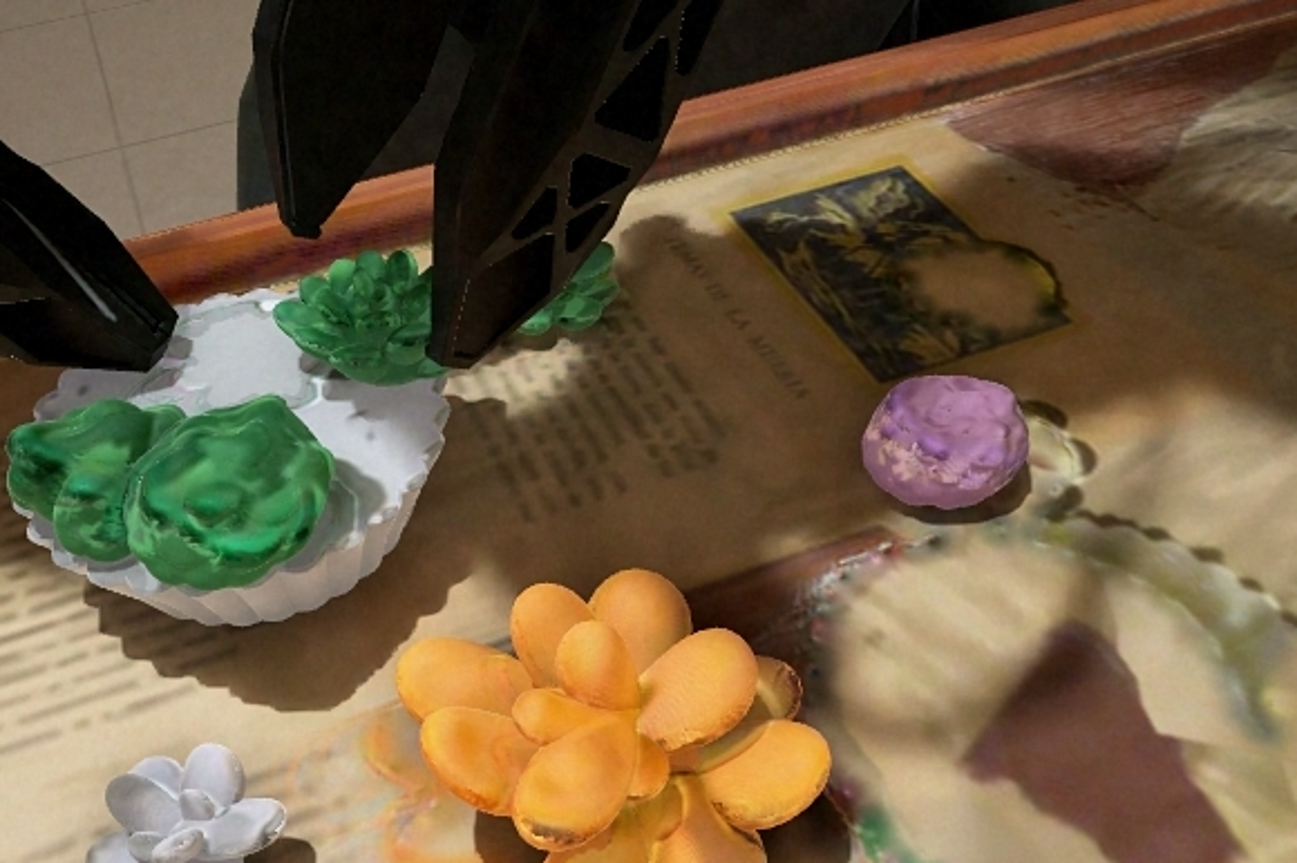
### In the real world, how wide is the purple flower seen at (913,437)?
2.7 cm

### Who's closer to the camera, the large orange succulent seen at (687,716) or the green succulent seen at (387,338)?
the large orange succulent

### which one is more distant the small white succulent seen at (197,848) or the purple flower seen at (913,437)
the purple flower

